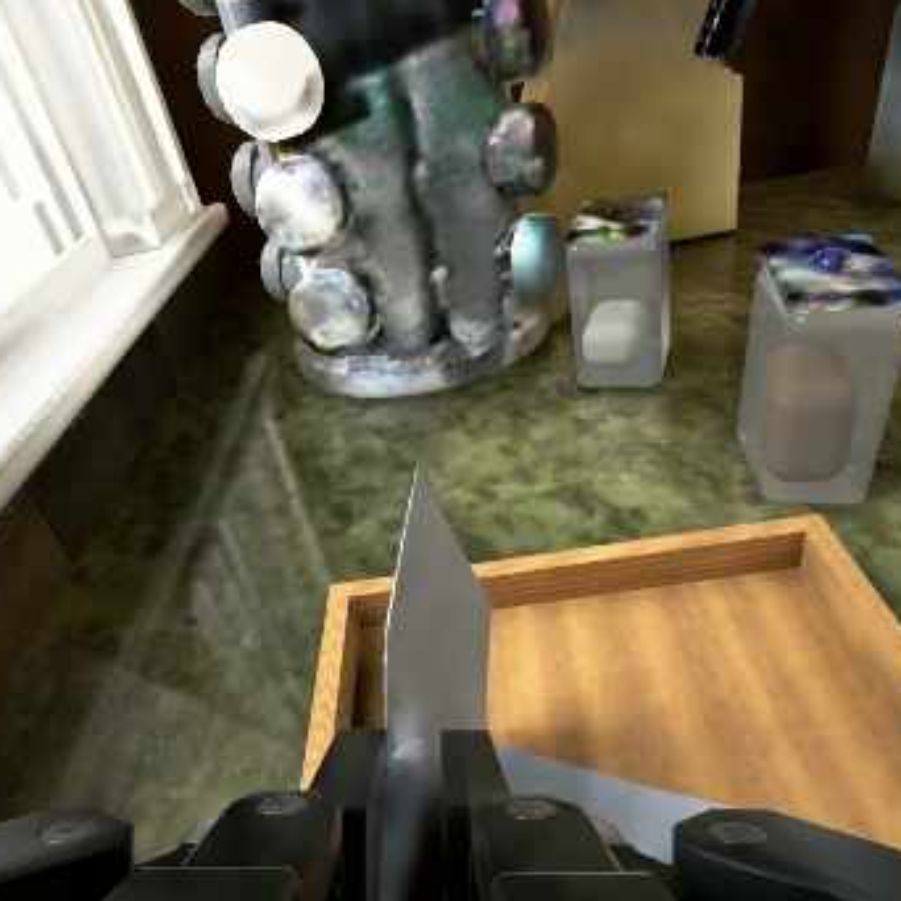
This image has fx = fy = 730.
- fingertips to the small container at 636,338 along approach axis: 25.7 centimetres.
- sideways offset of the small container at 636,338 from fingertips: Right: 11.1 centimetres.
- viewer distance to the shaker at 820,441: 28.0 centimetres.
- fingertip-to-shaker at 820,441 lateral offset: Right: 15.2 centimetres.
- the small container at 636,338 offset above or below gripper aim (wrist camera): Up: 15.0 centimetres.
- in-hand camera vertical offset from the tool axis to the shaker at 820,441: Up: 8.1 centimetres.
